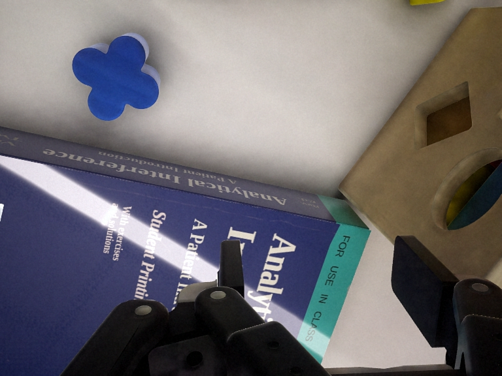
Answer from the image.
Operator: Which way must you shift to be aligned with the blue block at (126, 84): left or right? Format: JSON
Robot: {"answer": "left"}
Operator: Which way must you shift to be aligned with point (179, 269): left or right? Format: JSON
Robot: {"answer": "left"}
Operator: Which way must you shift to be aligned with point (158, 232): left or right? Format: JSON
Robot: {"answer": "left"}
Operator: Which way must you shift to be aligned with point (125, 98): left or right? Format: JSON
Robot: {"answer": "left"}
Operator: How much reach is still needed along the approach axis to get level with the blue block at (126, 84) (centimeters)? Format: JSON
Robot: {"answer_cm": 8.2}
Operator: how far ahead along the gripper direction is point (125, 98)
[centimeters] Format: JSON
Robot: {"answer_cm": 8.2}
